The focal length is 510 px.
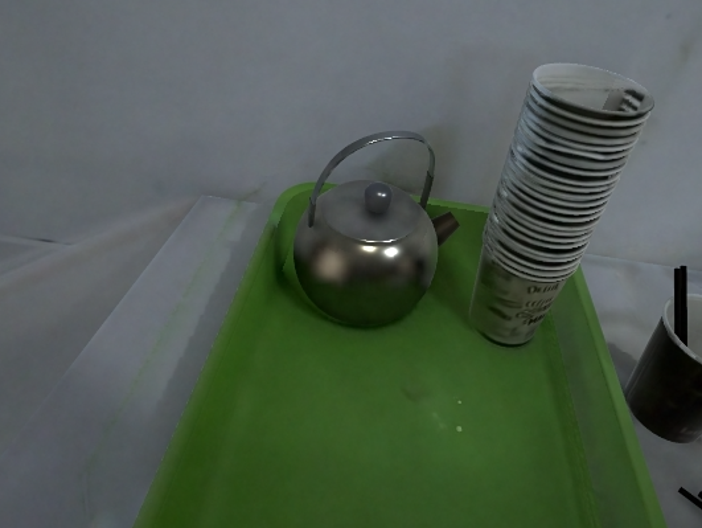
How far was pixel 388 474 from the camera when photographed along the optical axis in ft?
1.156

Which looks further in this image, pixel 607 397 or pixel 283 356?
pixel 283 356

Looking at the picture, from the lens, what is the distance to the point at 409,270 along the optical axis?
391 mm

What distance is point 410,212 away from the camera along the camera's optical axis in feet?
1.339

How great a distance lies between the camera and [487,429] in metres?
0.379

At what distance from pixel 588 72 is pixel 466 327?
0.737 ft

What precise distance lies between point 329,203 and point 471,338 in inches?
6.36

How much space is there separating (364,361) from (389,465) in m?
0.078

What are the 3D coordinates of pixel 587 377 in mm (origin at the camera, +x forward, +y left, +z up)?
(389, -175, -81)

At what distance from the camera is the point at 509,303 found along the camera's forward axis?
1.287ft

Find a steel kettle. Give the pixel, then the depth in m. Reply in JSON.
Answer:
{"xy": [349, 294], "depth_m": 0.392}

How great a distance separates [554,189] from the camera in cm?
31.4

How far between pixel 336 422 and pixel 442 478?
7.7 centimetres

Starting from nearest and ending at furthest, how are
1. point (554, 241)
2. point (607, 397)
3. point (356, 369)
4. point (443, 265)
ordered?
point (554, 241) → point (607, 397) → point (356, 369) → point (443, 265)

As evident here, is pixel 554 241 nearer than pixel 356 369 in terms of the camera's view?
Yes

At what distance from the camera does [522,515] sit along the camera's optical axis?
341mm

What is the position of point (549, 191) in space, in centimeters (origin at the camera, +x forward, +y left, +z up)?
(31.4, -12.5, 4.6)

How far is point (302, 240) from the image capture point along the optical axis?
407 mm
